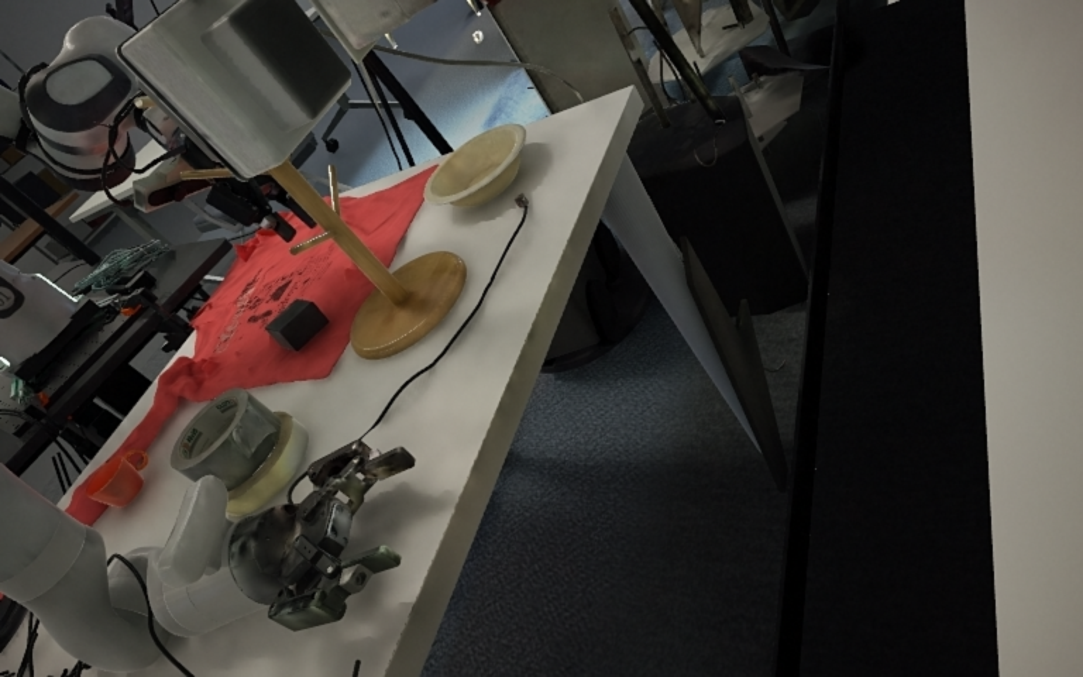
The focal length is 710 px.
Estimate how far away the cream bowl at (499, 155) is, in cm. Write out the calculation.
Real size ≈ 14.6 cm
Edges: (434, 204), (525, 135)
Size in the image = √((525 − 434)² + (204 − 135)²) = 114 px
Distance = focal length × real size ÷ size in the image = 710 × 14.6 ÷ 114 = 90.9 cm
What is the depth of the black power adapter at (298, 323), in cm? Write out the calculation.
Real size ≈ 7.0 cm
Edges: (277, 342), (317, 307)
Size in the image = √((317 − 277)² + (342 − 307)²) = 53 px
Distance = focal length × real size ÷ size in the image = 710 × 7.0 ÷ 53 = 93.8 cm
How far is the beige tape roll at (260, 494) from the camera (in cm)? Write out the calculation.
Real size ≈ 10.7 cm
Edges: (244, 514), (297, 420)
Size in the image = √((297 − 244)² + (514 − 420)²) = 108 px
Distance = focal length × real size ÷ size in the image = 710 × 10.7 ÷ 108 = 70.3 cm
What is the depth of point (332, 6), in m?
0.587
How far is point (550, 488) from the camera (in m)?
1.558
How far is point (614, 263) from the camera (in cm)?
189.3
